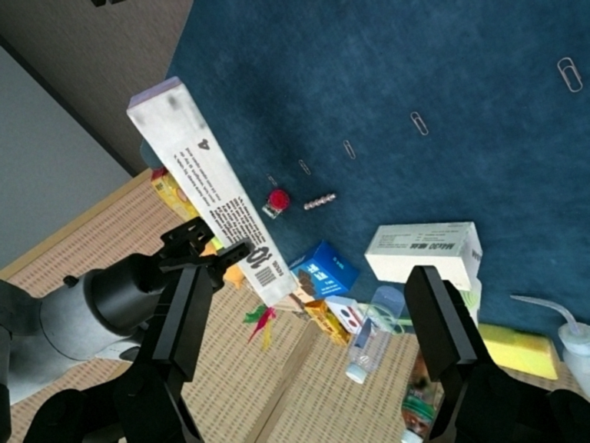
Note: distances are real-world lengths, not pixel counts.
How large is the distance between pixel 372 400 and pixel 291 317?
419 millimetres

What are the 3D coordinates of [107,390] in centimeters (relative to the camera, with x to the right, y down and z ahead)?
(-5.5, 4.9, 8.1)

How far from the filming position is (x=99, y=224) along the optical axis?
97.8 cm

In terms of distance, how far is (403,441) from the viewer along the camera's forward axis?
43.1 cm

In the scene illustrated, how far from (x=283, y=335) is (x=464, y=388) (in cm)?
112.7

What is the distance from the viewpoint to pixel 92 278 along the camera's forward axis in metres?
0.30

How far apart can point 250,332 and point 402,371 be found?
60.3cm

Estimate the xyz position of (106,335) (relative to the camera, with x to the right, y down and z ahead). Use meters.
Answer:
(-0.194, 0.117, 0.285)

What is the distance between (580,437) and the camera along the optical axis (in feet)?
0.23

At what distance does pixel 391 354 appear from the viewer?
1.11 meters

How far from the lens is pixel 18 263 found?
84.6cm

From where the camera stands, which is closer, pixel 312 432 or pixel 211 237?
pixel 211 237

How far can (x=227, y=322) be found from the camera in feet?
3.53

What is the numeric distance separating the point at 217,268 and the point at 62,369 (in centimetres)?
19.8

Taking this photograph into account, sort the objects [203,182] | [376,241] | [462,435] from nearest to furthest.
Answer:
[462,435]
[203,182]
[376,241]

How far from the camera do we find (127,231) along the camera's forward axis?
1017 mm

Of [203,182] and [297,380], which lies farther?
[297,380]
